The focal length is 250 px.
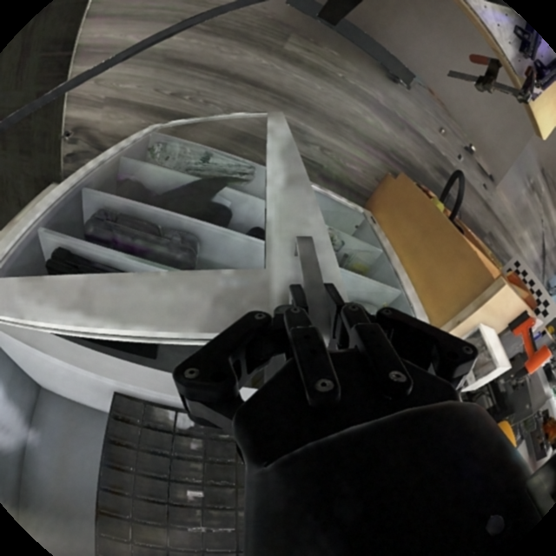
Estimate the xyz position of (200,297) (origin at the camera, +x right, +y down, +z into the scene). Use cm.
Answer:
(-6.0, 1.5, 18.3)

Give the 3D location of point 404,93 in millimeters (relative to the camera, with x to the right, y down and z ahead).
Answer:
(646, -944, 893)

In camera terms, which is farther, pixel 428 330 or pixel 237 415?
pixel 428 330

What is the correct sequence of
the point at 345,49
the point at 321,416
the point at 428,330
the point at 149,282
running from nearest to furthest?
the point at 321,416 < the point at 428,330 < the point at 149,282 < the point at 345,49

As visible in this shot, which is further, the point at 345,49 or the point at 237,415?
the point at 345,49

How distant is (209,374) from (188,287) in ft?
0.403

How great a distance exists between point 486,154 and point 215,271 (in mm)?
1852

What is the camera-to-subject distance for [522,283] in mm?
899

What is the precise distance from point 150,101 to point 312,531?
4.661 feet

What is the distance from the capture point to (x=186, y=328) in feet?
0.534

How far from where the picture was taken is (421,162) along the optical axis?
1.173 meters

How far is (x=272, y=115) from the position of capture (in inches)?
31.95

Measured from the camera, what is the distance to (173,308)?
0.572 ft

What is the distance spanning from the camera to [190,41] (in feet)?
2.302

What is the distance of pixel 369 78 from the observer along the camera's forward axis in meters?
0.860

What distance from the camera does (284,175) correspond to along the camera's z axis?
35.0 cm

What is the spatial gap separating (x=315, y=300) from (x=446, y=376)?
8.9cm
